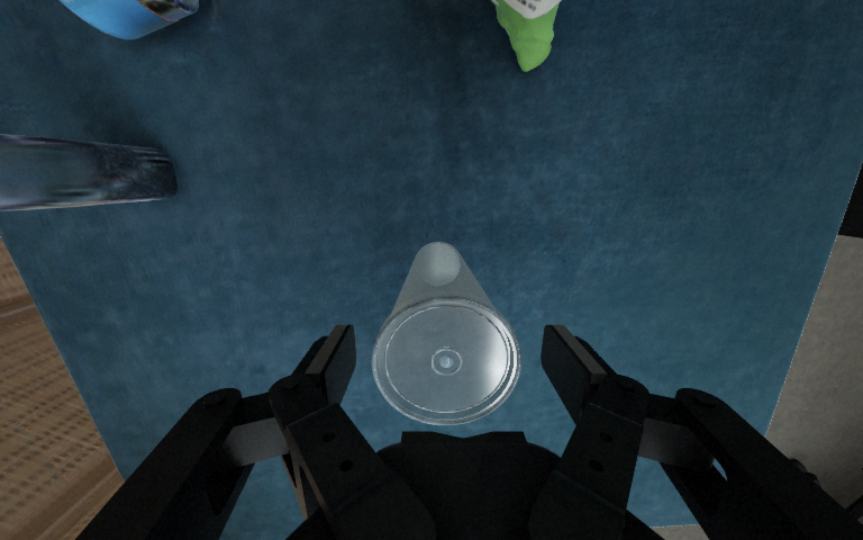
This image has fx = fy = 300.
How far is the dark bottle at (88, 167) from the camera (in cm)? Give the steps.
True span: about 3.8 cm
Edges: (88, 141), (88, 205)
Span in pixels = 205 - 141 = 64 px
Distance from the camera = focal length * true span / span in pixels = 300 * 3.8 / 64 = 17.8 cm
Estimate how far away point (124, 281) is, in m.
0.259
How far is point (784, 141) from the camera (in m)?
0.227
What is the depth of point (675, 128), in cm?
22.4
